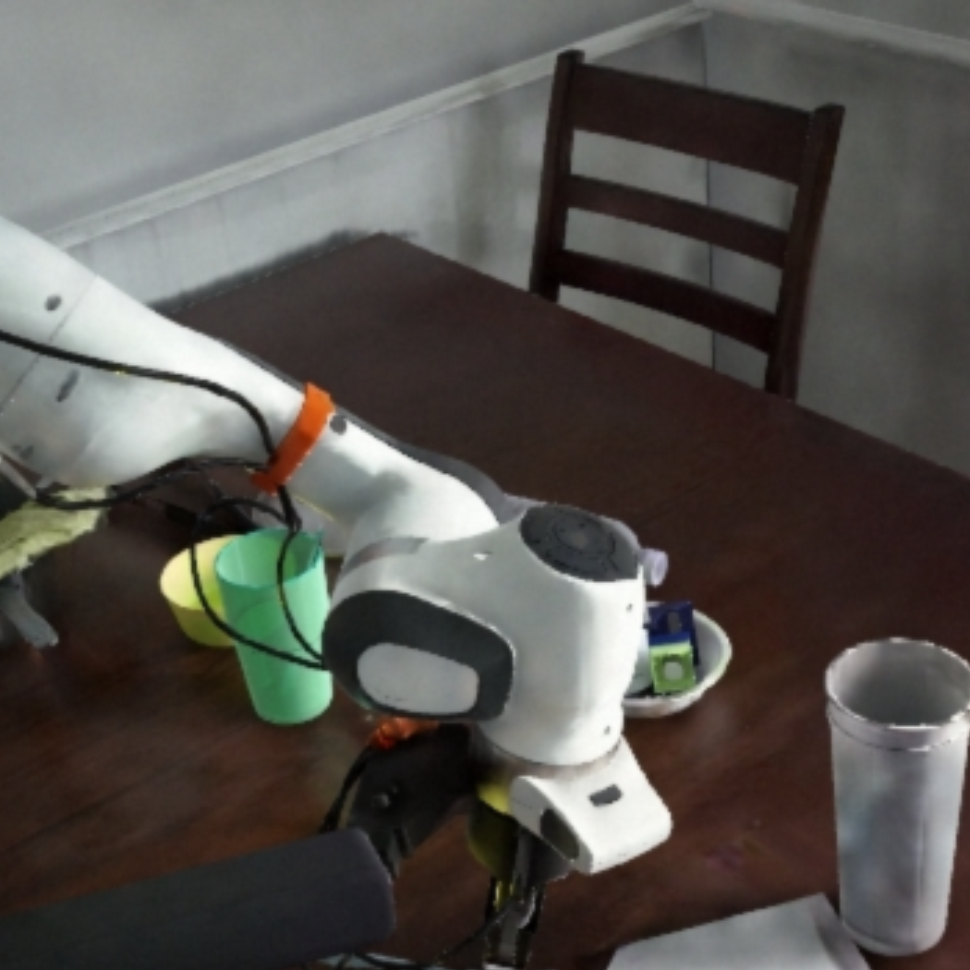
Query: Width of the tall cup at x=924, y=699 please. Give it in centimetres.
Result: 7.6 cm.
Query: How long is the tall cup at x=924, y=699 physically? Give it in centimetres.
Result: 20.9 cm.
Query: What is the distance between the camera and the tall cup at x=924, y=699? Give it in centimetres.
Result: 117.6 cm.
